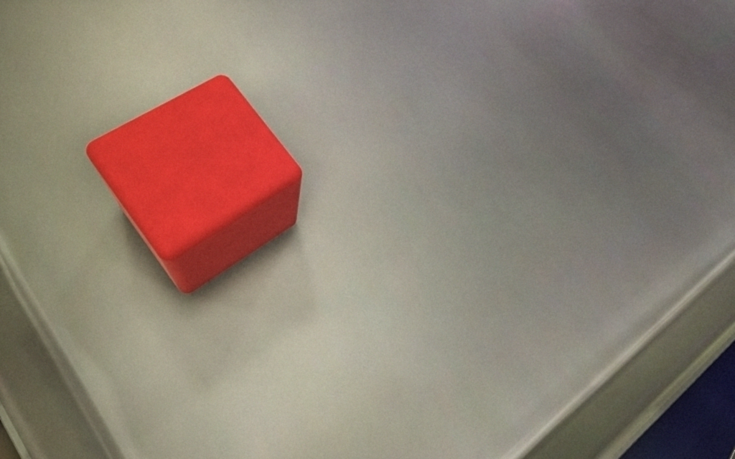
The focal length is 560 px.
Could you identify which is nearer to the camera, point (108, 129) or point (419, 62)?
point (108, 129)

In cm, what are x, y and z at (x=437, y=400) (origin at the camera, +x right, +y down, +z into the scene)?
(2.0, 4.9, 16.2)

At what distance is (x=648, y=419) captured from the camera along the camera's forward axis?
15.2 centimetres

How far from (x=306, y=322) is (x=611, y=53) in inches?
6.19

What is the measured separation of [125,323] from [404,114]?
0.110m

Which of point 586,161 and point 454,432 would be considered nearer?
point 454,432

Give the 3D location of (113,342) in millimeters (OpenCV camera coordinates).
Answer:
(-69, 31, 153)

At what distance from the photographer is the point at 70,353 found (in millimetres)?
151

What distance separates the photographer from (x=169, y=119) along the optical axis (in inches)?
5.43

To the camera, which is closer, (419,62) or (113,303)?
(113,303)

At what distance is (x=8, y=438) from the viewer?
14.4cm

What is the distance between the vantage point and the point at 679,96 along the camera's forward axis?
216 mm

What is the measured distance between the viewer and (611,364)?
174 millimetres

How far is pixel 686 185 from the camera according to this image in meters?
0.202

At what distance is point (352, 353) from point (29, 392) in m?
0.082

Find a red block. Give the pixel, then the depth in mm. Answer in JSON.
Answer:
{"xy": [217, 196], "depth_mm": 133}

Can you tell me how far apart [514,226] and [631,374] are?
0.057 meters

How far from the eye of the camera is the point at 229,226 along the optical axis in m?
0.135
